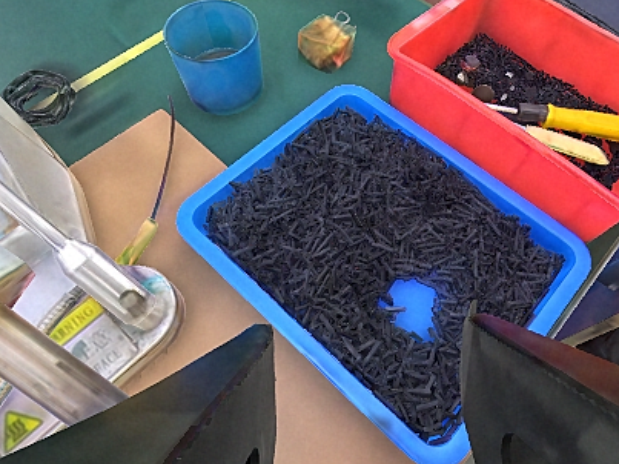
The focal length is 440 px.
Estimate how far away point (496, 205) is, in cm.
29.8
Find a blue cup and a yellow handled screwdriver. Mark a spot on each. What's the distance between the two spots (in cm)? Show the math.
Blue cup: pixel (197, 31), depth ≈ 34.2 cm
Yellow handled screwdriver: pixel (567, 119), depth ≈ 32.0 cm
Offset across the image ≈ 28.8 cm
Depth offset = 34.2 - 32.0 = 2.2 cm
Total distance = √(offset across the image² + depth offset²) = √(28.8² + 2.2²) = 28.9 cm
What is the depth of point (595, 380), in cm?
3.9
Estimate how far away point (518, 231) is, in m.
0.288
